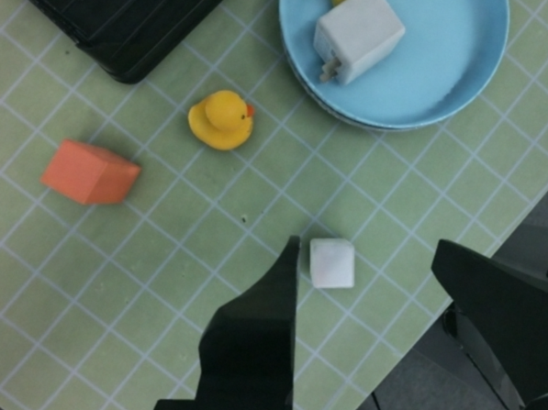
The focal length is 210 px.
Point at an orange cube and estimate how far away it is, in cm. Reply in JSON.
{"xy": [87, 167], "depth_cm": 15.2}
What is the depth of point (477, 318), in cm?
9.7
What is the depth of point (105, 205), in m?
0.187
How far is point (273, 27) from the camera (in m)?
0.193
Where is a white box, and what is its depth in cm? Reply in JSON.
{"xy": [361, 44], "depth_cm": 15.3}
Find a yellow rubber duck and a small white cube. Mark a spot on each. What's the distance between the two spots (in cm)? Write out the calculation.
Yellow rubber duck: at (221, 109), depth ~ 14.9 cm
Small white cube: at (335, 257), depth ~ 16.5 cm
Gap across the image ~ 13.6 cm
Depth gap = 16.5 - 14.9 = 1.6 cm
Total distance = sqrt(gap across the image**2 + depth gap**2) = sqrt(13.6**2 + 1.6**2) = 13.7 cm
